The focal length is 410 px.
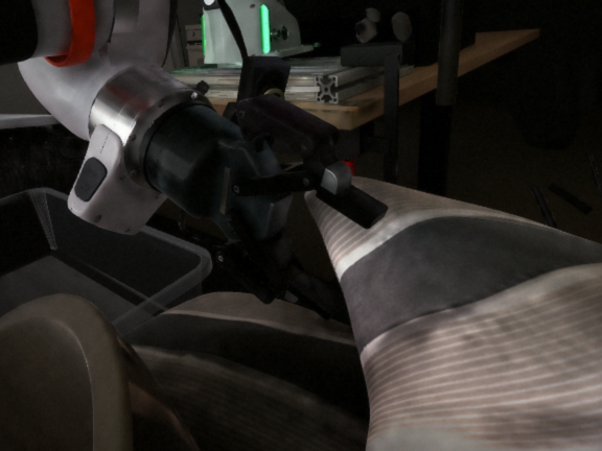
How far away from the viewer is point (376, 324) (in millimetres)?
230

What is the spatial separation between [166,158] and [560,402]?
25.0 cm

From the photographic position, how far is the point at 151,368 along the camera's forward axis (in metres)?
0.337

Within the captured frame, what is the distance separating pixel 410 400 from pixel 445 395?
0.057 ft

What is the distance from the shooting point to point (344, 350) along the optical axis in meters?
0.324

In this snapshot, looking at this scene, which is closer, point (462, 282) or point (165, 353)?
point (462, 282)

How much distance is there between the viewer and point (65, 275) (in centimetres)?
78.8

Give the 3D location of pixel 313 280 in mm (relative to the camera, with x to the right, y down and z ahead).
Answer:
(8, 39, 296)

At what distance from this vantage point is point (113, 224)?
31.7cm

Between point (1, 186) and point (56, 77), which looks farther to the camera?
point (1, 186)

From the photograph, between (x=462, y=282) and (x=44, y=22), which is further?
(x=44, y=22)

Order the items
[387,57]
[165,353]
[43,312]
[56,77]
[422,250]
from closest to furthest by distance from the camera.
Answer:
[43,312] < [422,250] < [56,77] < [165,353] < [387,57]

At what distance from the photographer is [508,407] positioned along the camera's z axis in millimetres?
171

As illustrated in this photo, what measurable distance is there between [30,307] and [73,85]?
0.182 meters

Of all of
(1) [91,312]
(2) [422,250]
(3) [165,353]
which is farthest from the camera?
(3) [165,353]

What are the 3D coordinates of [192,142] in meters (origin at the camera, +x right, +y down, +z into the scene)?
(-0.072, -0.055, 0.271)

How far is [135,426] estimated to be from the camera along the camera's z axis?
119 mm

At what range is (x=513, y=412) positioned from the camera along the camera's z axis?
16.9 cm

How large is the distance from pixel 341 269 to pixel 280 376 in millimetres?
95

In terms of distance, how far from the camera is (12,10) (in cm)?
22.9

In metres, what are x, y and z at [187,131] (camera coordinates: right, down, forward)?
(-0.077, -0.064, 0.276)

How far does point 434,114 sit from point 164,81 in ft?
4.857

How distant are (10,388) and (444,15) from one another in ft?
1.799
